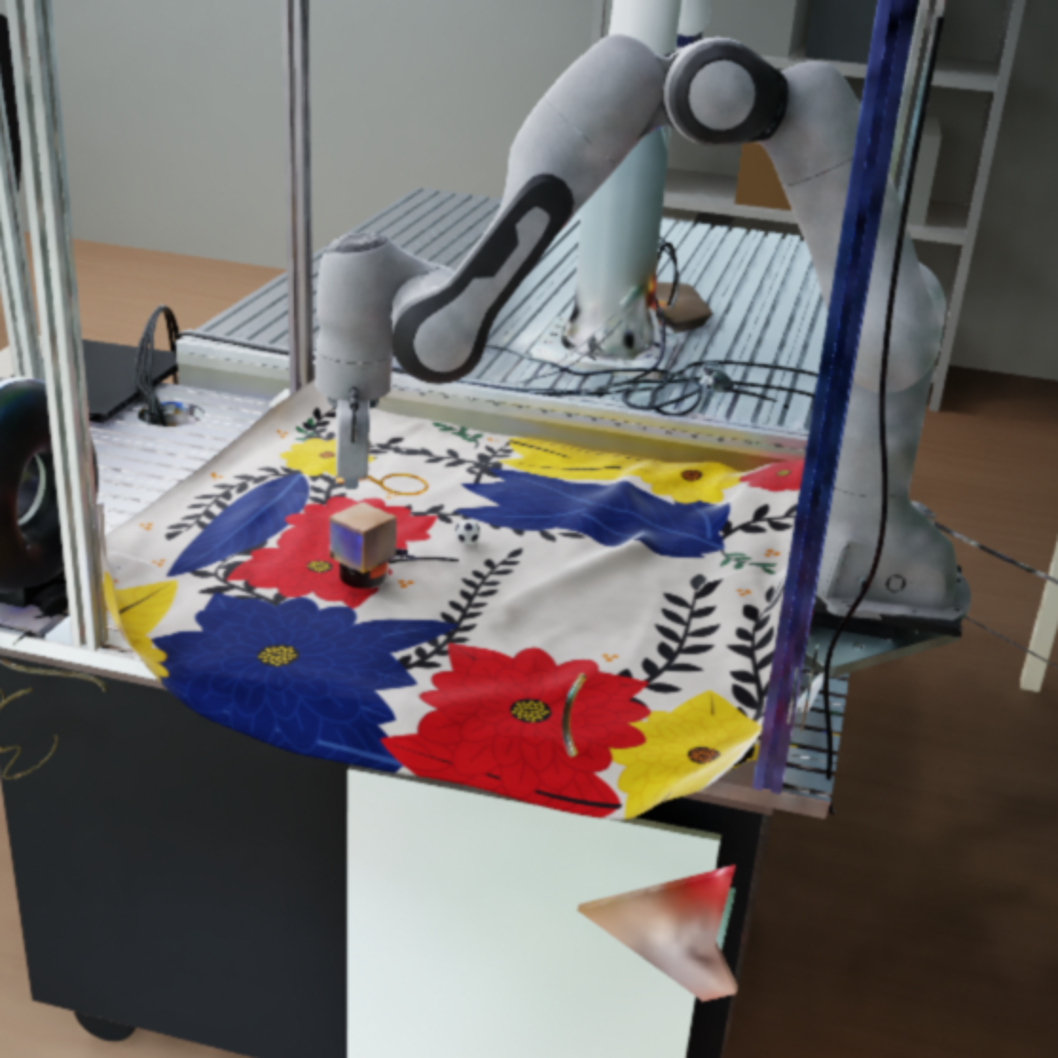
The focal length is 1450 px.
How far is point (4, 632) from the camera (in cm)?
167.3
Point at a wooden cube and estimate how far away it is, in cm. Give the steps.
Location: (357, 529)
Opposite edges: (329, 537), (396, 537)
Apparent size = 396 - 329 = 67 px
True size ~ 8.2 cm
Depth = focal length * true size / apparent size = 1450 * 8.2 / 67 = 177.5 cm
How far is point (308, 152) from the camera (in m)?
2.131
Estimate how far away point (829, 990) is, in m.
2.311
